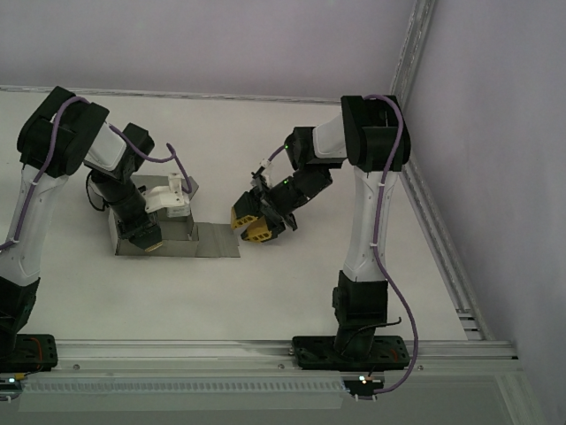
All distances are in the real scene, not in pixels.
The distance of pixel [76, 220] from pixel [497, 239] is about 2.5 ft.
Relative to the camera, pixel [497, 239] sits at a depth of 10.8 ft.
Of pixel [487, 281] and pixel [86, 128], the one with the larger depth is pixel [487, 281].
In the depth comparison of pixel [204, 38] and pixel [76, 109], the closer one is pixel [76, 109].
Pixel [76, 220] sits 10.6 ft from the camera.
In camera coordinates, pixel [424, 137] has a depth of 11.9 ft.
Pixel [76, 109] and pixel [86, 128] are 0.2 ft apart.
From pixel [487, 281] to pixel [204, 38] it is 2.5 ft.
